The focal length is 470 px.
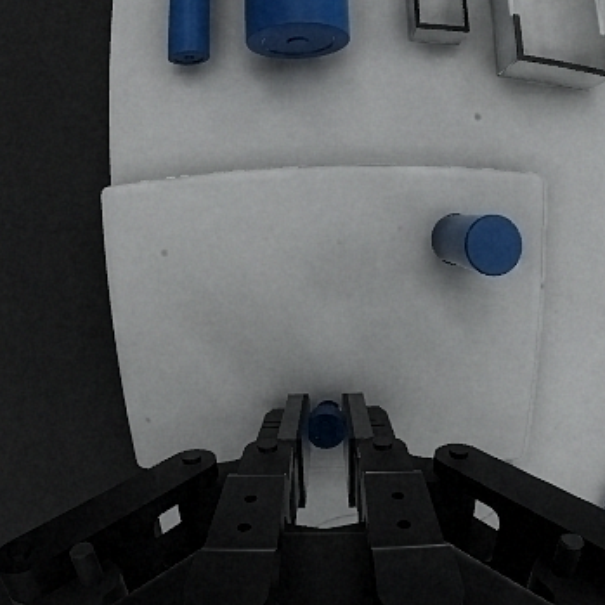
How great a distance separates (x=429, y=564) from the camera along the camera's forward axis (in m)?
0.057

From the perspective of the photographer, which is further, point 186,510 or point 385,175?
point 385,175

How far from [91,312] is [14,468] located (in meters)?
0.098

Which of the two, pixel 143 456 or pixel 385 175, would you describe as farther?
pixel 143 456

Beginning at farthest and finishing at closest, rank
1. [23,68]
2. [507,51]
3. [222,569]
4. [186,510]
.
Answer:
1. [23,68]
2. [507,51]
3. [186,510]
4. [222,569]

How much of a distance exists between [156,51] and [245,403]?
0.442 feet

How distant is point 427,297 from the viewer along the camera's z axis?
0.497 ft

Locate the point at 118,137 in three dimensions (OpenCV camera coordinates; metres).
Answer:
(-0.068, -0.063, 0.161)

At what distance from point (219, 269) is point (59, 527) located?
0.314 ft

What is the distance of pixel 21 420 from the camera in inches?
7.47

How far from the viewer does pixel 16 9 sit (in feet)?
0.518

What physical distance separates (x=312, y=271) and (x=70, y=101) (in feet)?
0.403

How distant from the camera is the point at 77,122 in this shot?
16.6 cm

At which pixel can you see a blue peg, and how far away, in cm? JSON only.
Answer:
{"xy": [489, 250], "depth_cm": 11.3}

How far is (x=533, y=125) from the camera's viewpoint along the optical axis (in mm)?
152

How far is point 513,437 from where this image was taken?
6.22 inches

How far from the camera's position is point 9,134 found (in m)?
0.168

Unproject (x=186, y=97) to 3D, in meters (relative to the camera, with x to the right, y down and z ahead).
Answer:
(-0.042, -0.075, 0.158)
